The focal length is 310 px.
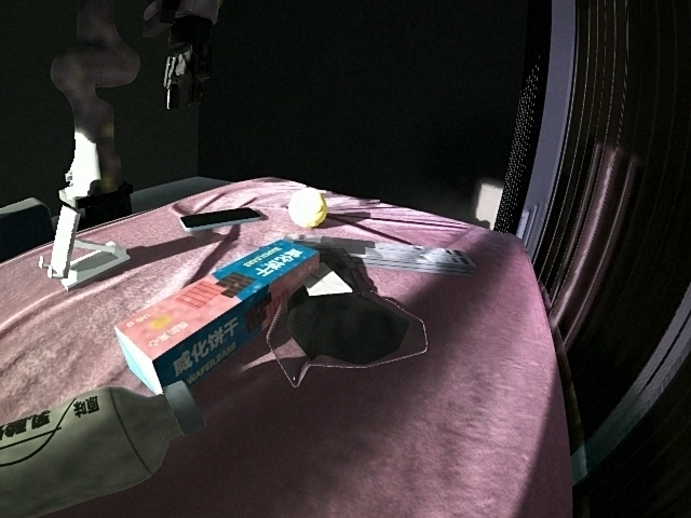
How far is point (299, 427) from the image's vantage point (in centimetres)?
19.0

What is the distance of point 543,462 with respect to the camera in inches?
6.35

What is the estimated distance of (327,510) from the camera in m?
0.14

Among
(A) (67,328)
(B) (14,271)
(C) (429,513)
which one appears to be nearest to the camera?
(C) (429,513)

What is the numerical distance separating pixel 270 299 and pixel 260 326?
2.7 cm

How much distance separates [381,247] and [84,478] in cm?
43.1

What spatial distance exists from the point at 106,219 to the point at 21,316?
1.651 feet

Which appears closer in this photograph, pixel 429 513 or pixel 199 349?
pixel 429 513

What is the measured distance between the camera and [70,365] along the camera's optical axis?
0.18 m

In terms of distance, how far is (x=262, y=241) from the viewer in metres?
0.47

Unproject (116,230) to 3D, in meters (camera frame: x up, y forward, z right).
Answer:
(0.052, 0.453, -0.417)

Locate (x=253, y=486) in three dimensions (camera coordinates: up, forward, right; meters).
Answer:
(-0.135, 0.144, -0.055)

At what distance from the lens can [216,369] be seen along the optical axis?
0.744ft

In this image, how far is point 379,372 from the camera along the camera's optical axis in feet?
0.82

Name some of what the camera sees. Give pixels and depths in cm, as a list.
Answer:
- yellow ball (306,202): 50.5 cm
- plastic bag (309,332): 24.8 cm
- white drink bottle (95,461): 9.1 cm
- white phone stand (103,253): 35.3 cm
- smartphone (244,212): 57.2 cm
- long grey bar (431,261): 42.9 cm

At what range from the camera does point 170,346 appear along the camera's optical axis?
179 mm

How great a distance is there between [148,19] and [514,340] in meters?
0.71

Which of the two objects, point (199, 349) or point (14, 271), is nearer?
point (199, 349)
